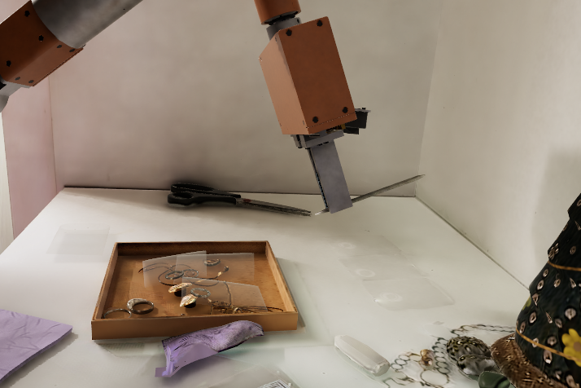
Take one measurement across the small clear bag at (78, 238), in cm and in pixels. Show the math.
Real size ≈ 5.5 cm
Edges: (53, 238), (106, 239)
Size in the image = √((106 − 53)² + (239 − 238)²) = 53 px
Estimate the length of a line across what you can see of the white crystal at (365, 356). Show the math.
Real size ≈ 5.1 cm
Edges: (334, 336), (387, 371)
Size in the image = √((387 − 334)² + (371 − 336)²) = 64 px
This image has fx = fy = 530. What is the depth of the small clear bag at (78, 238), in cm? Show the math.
Distance from the camera = focal length × real size / size in the image = 530 × 5.5 / 53 = 55.0 cm
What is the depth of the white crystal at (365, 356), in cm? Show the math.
Distance from the camera = focal length × real size / size in the image = 530 × 5.1 / 64 = 42.2 cm
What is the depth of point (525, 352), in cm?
41.3
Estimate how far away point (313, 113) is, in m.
0.443
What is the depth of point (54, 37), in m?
0.474
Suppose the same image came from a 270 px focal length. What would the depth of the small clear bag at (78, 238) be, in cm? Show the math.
Distance from the camera = focal length × real size / size in the image = 270 × 5.5 / 53 = 28.0 cm
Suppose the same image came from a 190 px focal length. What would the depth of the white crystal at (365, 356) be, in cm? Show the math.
Distance from the camera = focal length × real size / size in the image = 190 × 5.1 / 64 = 15.1 cm
